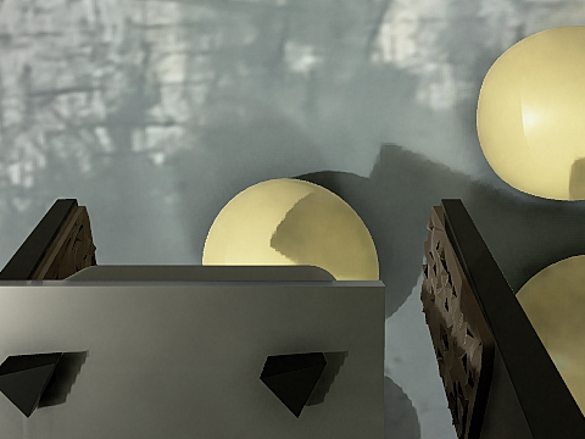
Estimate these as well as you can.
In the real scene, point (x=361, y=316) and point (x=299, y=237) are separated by 16.5 centimeters, point to point.
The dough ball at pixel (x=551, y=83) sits 20.6 centimeters from the camera.
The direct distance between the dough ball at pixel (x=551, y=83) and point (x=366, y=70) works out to 6.6 centimeters.
